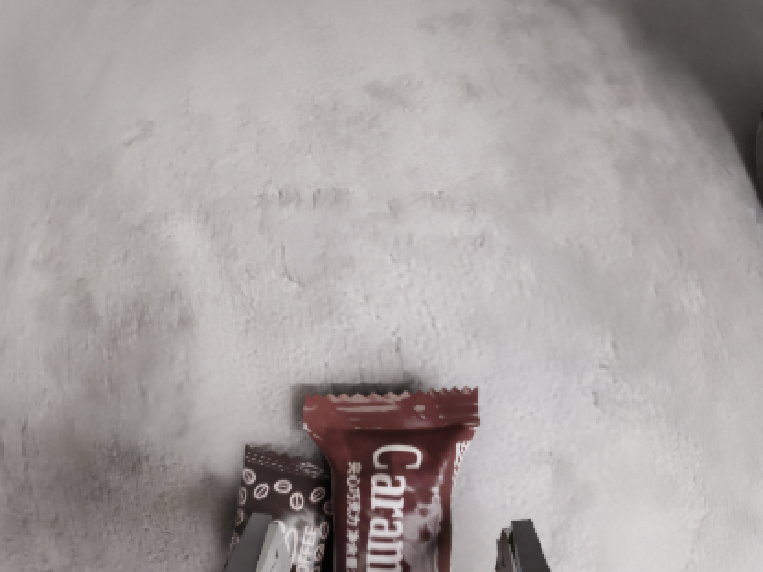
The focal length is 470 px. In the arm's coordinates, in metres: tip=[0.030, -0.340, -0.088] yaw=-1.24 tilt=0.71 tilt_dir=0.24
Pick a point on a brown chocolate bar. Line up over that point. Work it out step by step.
Brown chocolate bar: at (385, 488)
Going straight down, the gripper lands at: (390, 543)
Gap right in the picture ≈ -0.001 m
Gap up in the picture ≈ 0.013 m
Picture right, in the arm's axes = (cos(yaw), sin(yaw)) = (cos(-1.24), sin(-1.24)) = (0.325, -0.946)
Picture up, in the arm's axes = (-sin(yaw), cos(yaw)) = (0.946, 0.325)
Move = gap right × picture right + gap up × picture up = -0.001 × (0.325, -0.946) + 0.013 × (0.946, 0.325) = (0.012, 0.005) m
Goal = tip + move = (0.030, -0.340) + (0.012, 0.005) = (0.042, -0.335) m
Distance to move = √(0.012² + 0.005²) = 0.013 m
Lined up before moving (within 0.02 m)? 0.013 < 0.02, so yes
